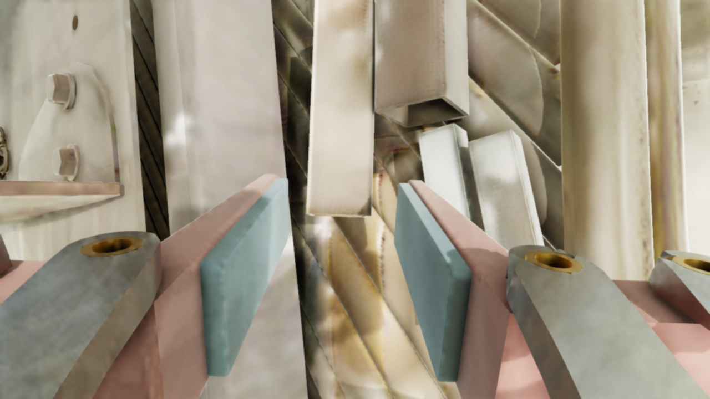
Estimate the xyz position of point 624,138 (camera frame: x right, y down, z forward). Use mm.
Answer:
(75, -17, 102)

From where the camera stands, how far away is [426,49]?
119 mm

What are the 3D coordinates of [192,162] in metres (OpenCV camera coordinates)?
(-0.058, -0.013, 0.130)

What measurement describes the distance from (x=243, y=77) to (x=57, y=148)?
10.7cm

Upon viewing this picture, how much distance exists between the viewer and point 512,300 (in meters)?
0.040

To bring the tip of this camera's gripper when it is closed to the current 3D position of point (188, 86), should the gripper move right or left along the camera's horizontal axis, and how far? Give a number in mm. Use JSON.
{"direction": "left", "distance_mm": 56}

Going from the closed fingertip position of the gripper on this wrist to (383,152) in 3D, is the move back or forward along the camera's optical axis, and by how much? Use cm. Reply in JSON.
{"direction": "forward", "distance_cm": 4.7}

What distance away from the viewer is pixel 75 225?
193mm

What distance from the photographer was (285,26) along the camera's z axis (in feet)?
0.659

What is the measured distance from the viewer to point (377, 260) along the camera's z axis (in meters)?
0.155

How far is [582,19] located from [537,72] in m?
0.019

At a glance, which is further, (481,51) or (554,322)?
(481,51)

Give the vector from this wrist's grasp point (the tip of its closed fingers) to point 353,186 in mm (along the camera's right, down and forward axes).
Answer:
(3, -8, 19)

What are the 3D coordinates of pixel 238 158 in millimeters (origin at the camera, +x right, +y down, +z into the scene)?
(-45, -16, 142)

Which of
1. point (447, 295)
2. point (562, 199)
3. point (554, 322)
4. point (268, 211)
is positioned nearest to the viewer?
point (554, 322)

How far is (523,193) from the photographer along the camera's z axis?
0.108 meters

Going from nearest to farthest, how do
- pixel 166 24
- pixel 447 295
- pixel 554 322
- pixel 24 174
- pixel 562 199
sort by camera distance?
1. pixel 554 322
2. pixel 447 295
3. pixel 562 199
4. pixel 166 24
5. pixel 24 174

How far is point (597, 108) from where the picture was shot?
0.105 m

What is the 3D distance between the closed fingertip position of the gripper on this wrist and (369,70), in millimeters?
56

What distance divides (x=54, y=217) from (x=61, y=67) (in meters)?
0.084

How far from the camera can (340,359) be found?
163 millimetres

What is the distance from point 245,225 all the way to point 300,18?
6.50 inches

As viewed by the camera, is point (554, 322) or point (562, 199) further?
point (562, 199)

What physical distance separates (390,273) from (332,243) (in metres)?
0.033

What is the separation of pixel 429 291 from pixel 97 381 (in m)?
0.050

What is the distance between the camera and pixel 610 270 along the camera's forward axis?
0.101m

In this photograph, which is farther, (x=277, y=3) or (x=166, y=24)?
(x=277, y=3)
